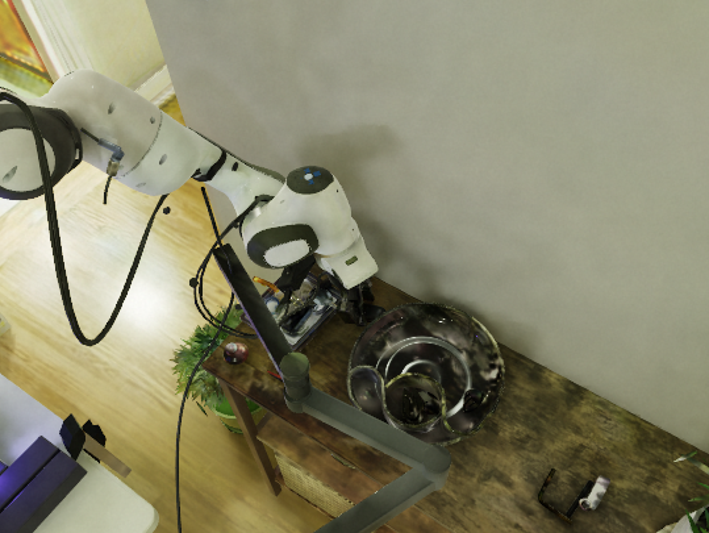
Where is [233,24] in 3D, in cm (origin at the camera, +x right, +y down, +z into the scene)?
(-18.6, -37.6, 102.4)

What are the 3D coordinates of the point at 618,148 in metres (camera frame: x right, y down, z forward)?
(0.317, -0.139, 0.755)

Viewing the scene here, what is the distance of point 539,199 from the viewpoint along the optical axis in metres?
0.886

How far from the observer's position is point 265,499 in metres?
1.774

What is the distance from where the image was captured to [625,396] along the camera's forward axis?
3.543 feet

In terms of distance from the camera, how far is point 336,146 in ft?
3.551

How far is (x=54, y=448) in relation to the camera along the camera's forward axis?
0.940 meters

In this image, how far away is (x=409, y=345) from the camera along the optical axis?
1180mm

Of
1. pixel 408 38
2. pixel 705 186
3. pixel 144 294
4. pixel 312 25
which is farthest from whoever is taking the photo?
pixel 144 294

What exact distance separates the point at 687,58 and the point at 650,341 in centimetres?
46.3

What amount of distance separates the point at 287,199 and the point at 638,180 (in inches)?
19.18

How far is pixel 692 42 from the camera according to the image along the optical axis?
0.625m

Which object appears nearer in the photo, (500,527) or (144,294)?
(500,527)

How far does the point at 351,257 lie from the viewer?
3.412 feet

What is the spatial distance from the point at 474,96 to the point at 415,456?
49.0 cm

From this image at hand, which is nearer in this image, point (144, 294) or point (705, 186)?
point (705, 186)

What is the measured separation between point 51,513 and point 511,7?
3.017ft
